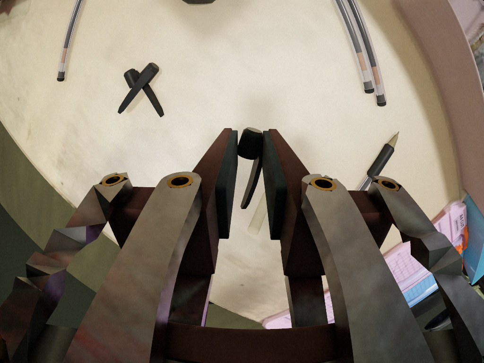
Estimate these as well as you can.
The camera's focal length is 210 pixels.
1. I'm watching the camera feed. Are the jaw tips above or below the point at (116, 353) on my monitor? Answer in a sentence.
In the 2D image, the jaw tips are above the point at (116, 353).
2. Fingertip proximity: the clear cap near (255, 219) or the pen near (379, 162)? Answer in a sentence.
Of the two candidates, the clear cap near (255, 219) and the pen near (379, 162), the one nearest the TCP is the clear cap.
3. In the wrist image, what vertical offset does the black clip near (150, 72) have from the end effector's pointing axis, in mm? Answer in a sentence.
From the hand camera's perspective, the black clip near (150, 72) is offset from the gripper centerline by 46mm up.
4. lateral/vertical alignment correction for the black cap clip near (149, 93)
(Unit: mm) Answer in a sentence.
Depth aside, aligning with the black cap clip near (149, 93) needs a move of 78mm left and 30mm up.
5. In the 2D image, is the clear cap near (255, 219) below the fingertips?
Yes.
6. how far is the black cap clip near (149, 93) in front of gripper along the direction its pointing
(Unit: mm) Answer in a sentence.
The gripper's remaining advance to be level with the black cap clip near (149, 93) is 52mm.
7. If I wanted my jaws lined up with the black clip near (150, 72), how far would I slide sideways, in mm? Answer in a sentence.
The horizontal offset in the image from the tool tip to the black clip near (150, 72) is 75mm left.
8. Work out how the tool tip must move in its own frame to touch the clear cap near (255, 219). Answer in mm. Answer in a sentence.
In gripper coordinates, the offset from the fingertips to the clear cap near (255, 219) is 7mm right, 86mm down and 49mm forward.
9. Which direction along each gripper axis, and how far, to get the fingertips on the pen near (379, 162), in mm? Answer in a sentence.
The fingertips will meet the pen near (379, 162) after a gripper-frame move of 119mm right, 24mm down and 50mm forward.
